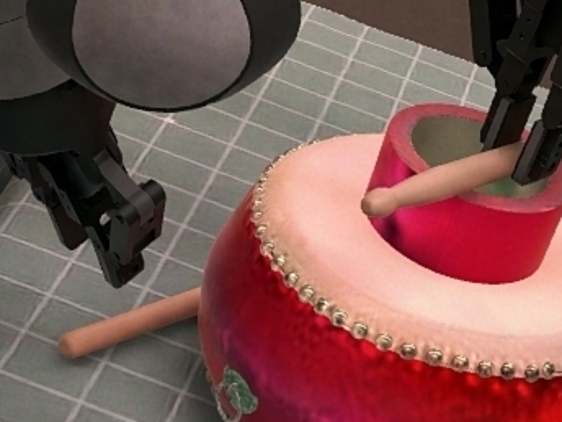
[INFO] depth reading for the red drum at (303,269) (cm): 82.5
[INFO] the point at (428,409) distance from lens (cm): 80.4
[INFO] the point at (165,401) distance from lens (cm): 90.0
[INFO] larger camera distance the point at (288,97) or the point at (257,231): point at (288,97)
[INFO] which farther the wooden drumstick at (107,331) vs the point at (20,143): wooden drumstick at (107,331)
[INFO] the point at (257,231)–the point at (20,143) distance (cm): 15.2
